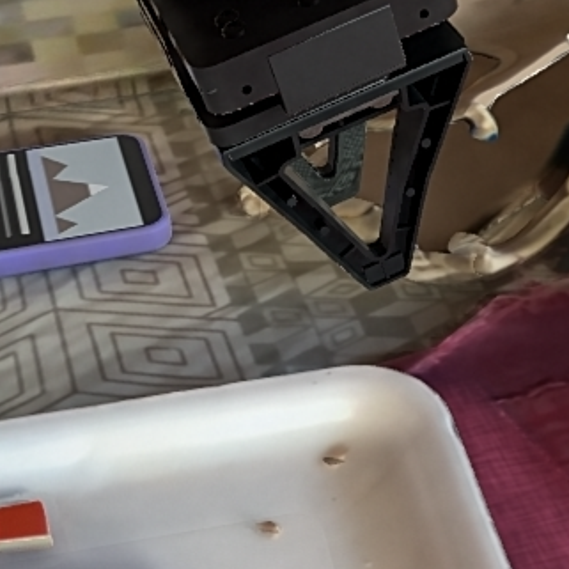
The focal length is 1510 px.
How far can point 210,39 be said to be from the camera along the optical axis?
35.1 centimetres

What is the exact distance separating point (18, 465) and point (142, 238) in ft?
0.454

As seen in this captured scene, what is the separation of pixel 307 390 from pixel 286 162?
0.127 m

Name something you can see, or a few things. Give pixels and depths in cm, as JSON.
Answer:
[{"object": "small red tile chip", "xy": [18, 525], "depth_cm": 45.5}]

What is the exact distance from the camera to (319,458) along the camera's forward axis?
0.474m

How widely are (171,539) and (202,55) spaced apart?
0.555ft

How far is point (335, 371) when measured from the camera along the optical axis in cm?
48.8

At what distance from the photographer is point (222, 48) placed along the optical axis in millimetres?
347

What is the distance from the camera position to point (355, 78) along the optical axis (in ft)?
1.163

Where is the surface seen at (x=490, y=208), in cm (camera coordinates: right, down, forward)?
(8.2, -3.0, 59.9)

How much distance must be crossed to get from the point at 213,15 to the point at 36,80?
329 mm

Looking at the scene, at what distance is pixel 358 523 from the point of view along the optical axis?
45.3 centimetres

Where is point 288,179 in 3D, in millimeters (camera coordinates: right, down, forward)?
(1, -26, 380)

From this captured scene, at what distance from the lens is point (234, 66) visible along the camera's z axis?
0.344 metres

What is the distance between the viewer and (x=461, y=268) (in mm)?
557
